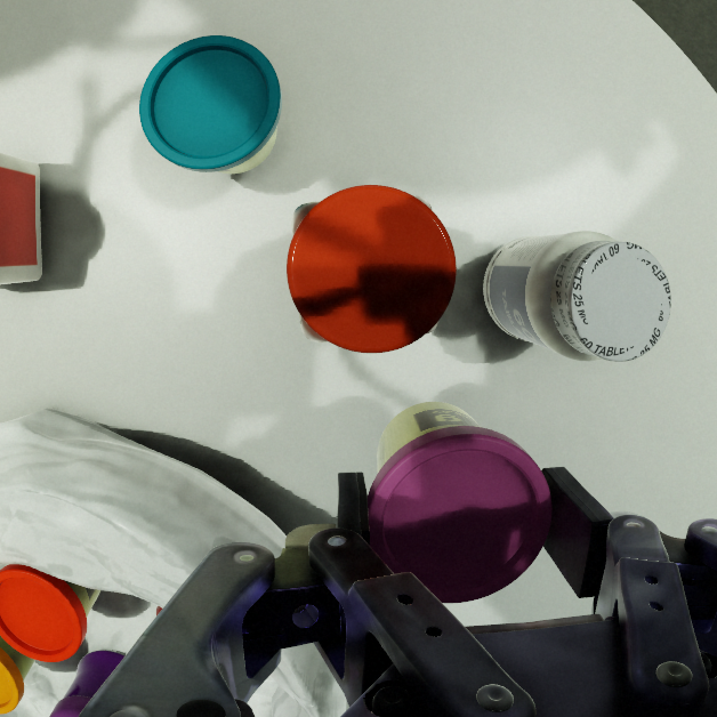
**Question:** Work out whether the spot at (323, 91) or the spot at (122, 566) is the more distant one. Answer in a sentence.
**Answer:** Depth comparison of the spot at (323, 91) and the spot at (122, 566): the farther is the spot at (323, 91).

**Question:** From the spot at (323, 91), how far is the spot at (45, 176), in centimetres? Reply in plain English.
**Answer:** Straight-line distance, the spot at (323, 91) to the spot at (45, 176): 13.4 cm.

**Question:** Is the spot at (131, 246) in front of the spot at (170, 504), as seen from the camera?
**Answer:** No

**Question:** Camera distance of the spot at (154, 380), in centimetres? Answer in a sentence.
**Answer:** From where the picture was taken, the spot at (154, 380) is about 25.7 cm away.

